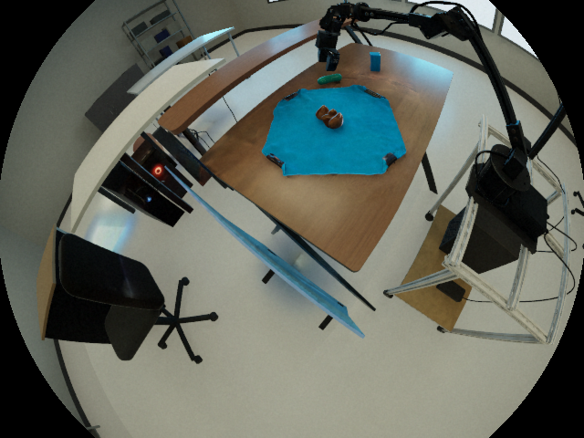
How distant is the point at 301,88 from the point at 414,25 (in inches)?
14.59

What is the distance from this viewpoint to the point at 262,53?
1.349 ft

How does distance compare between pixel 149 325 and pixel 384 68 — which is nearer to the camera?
pixel 384 68

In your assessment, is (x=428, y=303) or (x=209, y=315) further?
(x=209, y=315)

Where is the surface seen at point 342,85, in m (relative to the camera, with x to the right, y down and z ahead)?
(0.143, -0.378, 0.475)

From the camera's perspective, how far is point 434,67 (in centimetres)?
46.1

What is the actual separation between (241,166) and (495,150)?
52.5 cm

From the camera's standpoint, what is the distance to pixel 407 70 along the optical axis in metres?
0.466

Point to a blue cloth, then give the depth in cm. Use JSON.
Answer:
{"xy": [307, 144], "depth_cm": 39.9}

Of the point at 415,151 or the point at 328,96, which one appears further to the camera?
the point at 328,96

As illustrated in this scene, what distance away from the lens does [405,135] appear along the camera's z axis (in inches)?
14.23

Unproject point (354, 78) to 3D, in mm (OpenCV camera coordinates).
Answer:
(185, -414, 481)

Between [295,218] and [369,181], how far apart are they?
0.483 ft

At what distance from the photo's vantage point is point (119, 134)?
814 mm

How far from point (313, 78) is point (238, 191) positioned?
0.430m

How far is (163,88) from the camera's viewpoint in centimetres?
89.4

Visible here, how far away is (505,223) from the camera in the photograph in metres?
0.241

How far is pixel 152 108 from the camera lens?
2.578 feet
